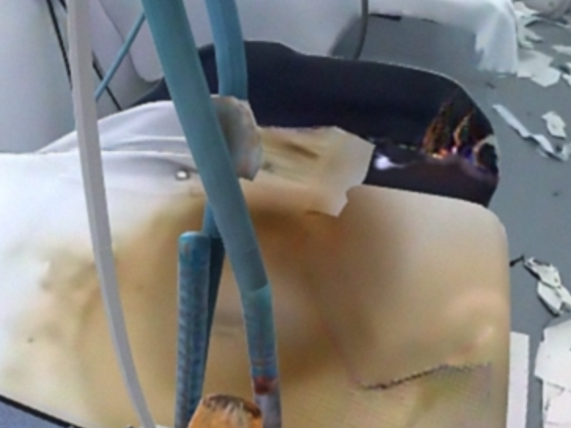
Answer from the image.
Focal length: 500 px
How far away from the viewer does the spot at pixel <472, 309> sit? Round it. Say it as you would aloud.
Thirty-two centimetres.
How far away from the viewer does the spot at pixel <370, 306> sit? Round it. Say it as you would aloud.
Thirty-two centimetres.
How far away from the viewer does the spot at pixel <534, 173> sit? Round it. Say it as you would aloud.
One hundred fifty-six centimetres.
How far away from the viewer does the spot at pixel <474, 298> sit? Round it. Say it as you would aloud.
Thirty-three centimetres.
